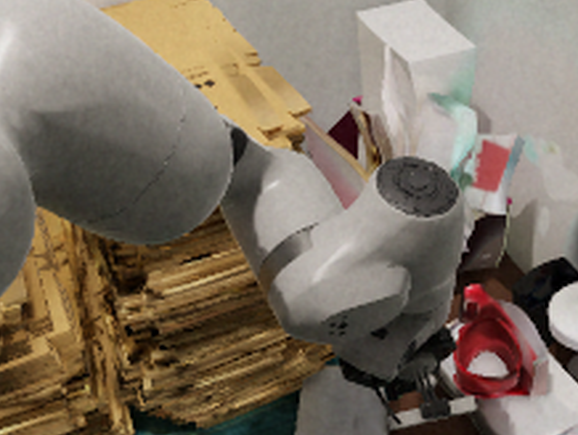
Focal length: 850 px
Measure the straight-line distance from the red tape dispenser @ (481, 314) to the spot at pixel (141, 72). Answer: 29.0 inches or so.
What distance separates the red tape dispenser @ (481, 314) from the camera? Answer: That's 43.1 inches.
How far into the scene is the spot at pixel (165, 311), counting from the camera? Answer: Roughly 36.8 inches from the viewpoint.
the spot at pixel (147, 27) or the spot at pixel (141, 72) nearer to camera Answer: Closer: the spot at pixel (141, 72)
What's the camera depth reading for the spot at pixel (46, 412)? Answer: It's 36.8 inches away.
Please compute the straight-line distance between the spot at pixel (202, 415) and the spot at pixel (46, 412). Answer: Close to 7.7 inches.
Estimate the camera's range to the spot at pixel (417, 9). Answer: Around 47.1 inches.
